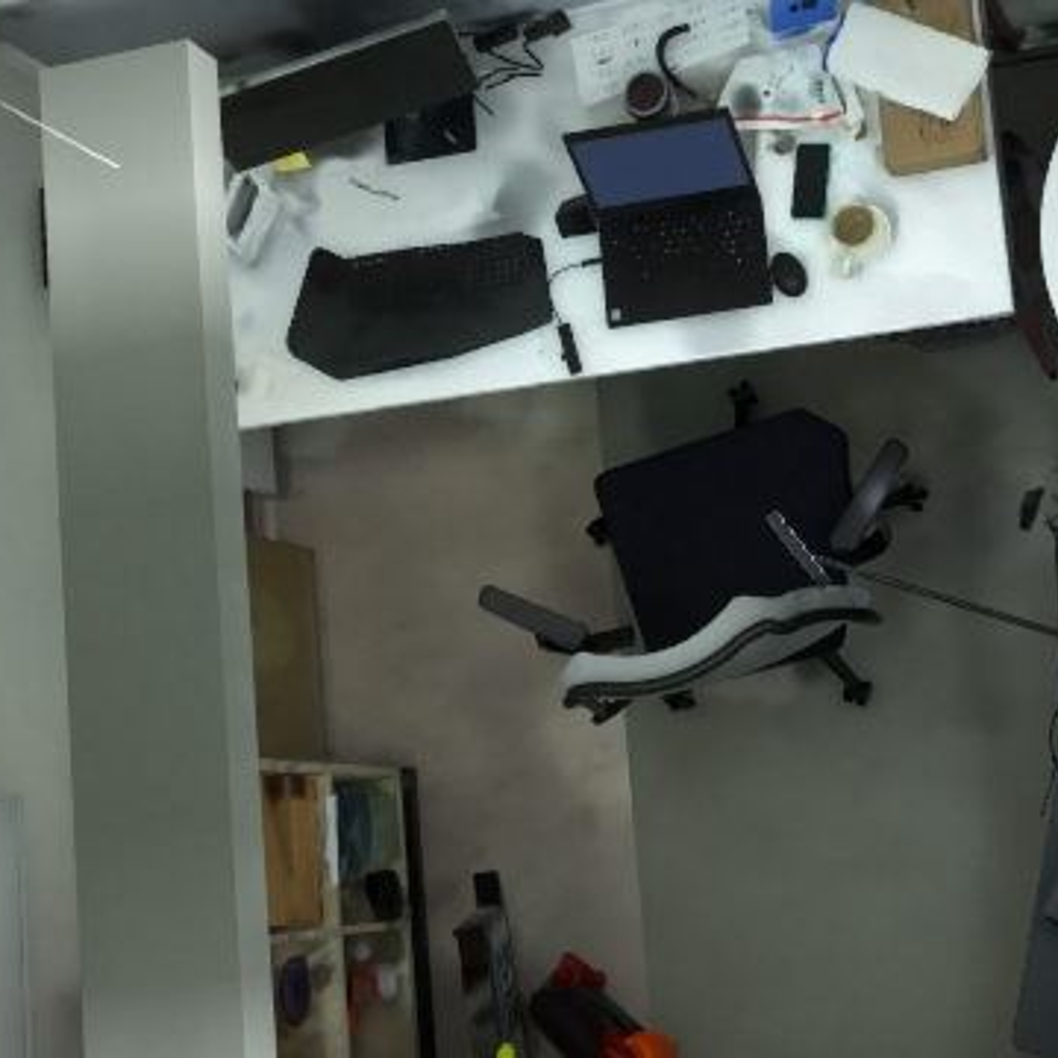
Prompt: Would you mind estimating how wide the black laptop @ column 662, row 254 is?
Response: about 1.1ft

Prompt: For my lab report, what is the width of the curved keyboard?
Response: about 0.8ft

Prompt: what is distance between the curved keyboard @ column 433, row 324 and the paper @ column 612, row 66
Response: about 2.0ft

Prompt: Let me check the distance from the black laptop @ column 662, row 254 to the desk chair @ column 700, row 562.
Response: about 2.1ft

